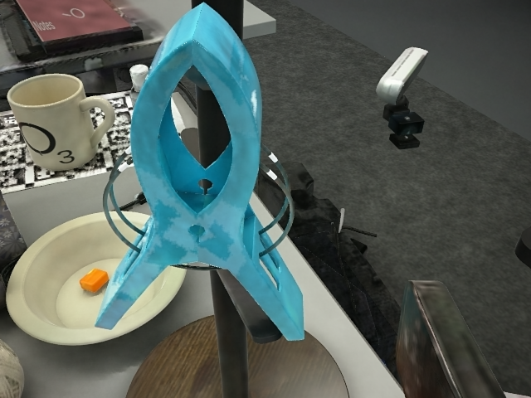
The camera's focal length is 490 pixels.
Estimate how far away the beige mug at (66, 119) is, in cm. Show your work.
Actual size ≈ 12.4 cm
Edges: (47, 73), (85, 163)
Apparent size = √((85 − 47)² + (163 − 73)²) = 98 px
Depth = focal length × actual size / apparent size = 490 × 12.4 / 98 = 62.0 cm
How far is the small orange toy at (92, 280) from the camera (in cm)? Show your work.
Actual size ≈ 2.4 cm
Edges: (84, 289), (104, 271)
Apparent size = √((104 − 84)² + (289 − 271)²) = 27 px
Depth = focal length × actual size / apparent size = 490 × 2.4 / 27 = 43.6 cm
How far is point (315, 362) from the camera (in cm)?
39.3
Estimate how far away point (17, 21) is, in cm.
97.2
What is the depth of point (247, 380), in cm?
33.8
